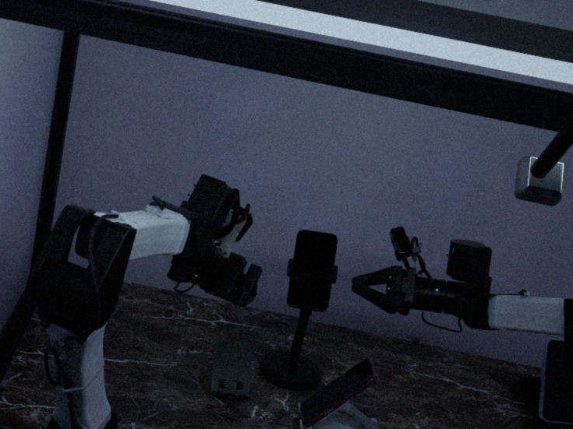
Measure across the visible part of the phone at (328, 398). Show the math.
Actual span ≈ 15.0 cm
Edges: (301, 418), (374, 367)
Apparent span = √((374 − 301)² + (418 − 367)²) = 89 px
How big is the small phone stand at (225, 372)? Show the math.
Actual span ≈ 10.2 cm
Edges: (225, 339), (225, 399)
Apparent span = 399 − 339 = 60 px
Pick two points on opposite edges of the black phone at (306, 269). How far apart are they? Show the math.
Actual span ≈ 6.9 cm
Edges: (292, 268), (331, 273)
Apparent span = √((331 − 292)² + (273 − 268)²) = 39 px
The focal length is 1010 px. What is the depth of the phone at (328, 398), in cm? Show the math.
Distance from the camera = focal length × actual span / apparent span = 1010 × 15.0 / 89 = 170.2 cm
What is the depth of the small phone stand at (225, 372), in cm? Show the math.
Distance from the camera = focal length × actual span / apparent span = 1010 × 10.2 / 60 = 171.7 cm
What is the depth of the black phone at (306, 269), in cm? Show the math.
Distance from the camera = focal length × actual span / apparent span = 1010 × 6.9 / 39 = 178.7 cm
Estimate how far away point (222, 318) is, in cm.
200.1
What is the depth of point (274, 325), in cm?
201.7
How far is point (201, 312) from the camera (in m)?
2.009
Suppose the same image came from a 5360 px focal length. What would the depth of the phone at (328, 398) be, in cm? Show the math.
Distance from the camera = focal length × actual span / apparent span = 5360 × 15.0 / 89 = 903.4 cm
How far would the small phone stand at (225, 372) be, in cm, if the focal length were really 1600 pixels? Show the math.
Distance from the camera = focal length × actual span / apparent span = 1600 × 10.2 / 60 = 272.0 cm
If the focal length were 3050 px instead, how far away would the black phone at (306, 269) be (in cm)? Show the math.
Distance from the camera = focal length × actual span / apparent span = 3050 × 6.9 / 39 = 539.6 cm
